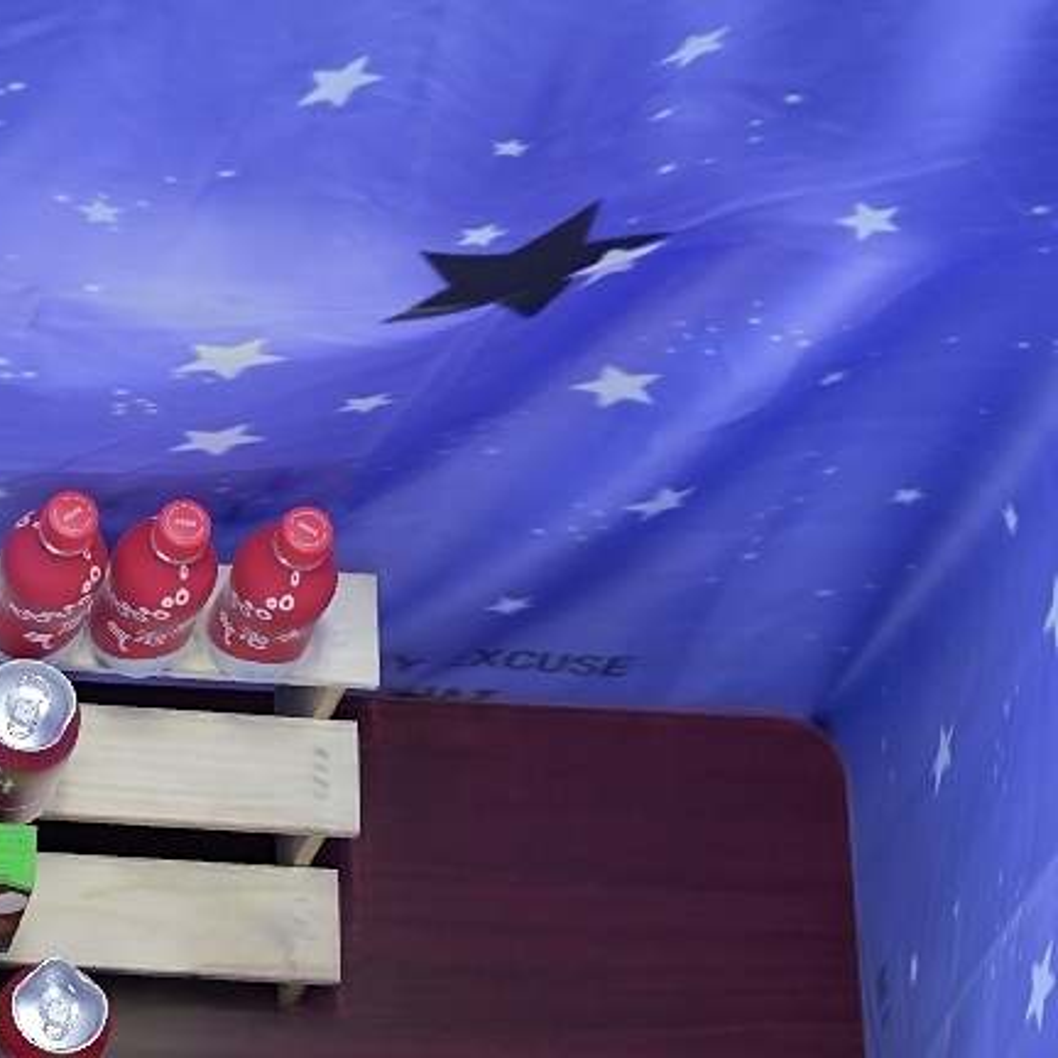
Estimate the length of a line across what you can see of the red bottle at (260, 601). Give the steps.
Real span: about 5.4 cm
Endpoints: (225, 584), (313, 628)
Span in pixels = sqrt((313 - 225)^2 + (628 - 584)^2) = 98 px
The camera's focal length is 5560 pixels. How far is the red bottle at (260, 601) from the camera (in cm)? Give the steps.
Distance = focal length * real span / span in pixels = 5560 * 5.4 / 98 = 306.4 cm
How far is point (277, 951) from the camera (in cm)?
321.8
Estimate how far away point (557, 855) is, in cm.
333.7
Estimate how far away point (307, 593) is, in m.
3.048
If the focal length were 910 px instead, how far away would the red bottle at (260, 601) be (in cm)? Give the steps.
Distance = focal length * real span / span in pixels = 910 * 5.4 / 98 = 50.1 cm
